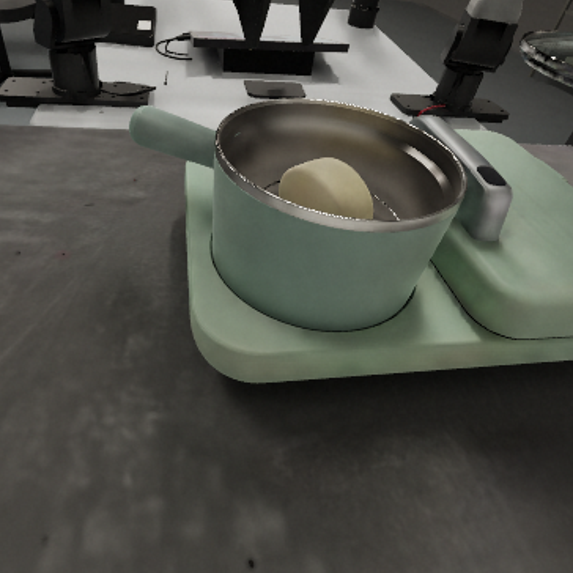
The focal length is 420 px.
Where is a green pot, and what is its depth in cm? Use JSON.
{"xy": [298, 257], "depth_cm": 22.8}
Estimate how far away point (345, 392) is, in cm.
29.4
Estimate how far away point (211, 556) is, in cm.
21.3
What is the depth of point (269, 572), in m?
0.211
